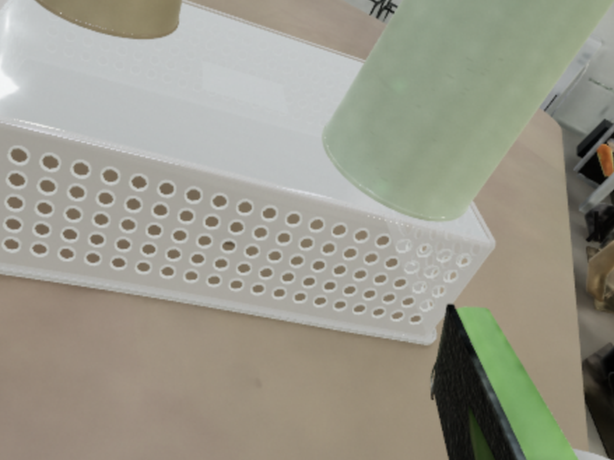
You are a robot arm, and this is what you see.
Estimate how far from the lens the white plastic basket located at (x=231, y=112) is. Reply in plain English.
As far as I can tell, the white plastic basket located at (x=231, y=112) is 26.5 centimetres from the camera.
Estimate how far from the lens the green cup located at (x=421, y=116) is. Reply in plain English.
As far as I can tell, the green cup located at (x=421, y=116) is 23.0 centimetres from the camera.
Estimate how far from the lens the surface at (x=460, y=360) is. Reply in plain English.
As far as I can tell, the surface at (x=460, y=360) is 8.2 centimetres from the camera.
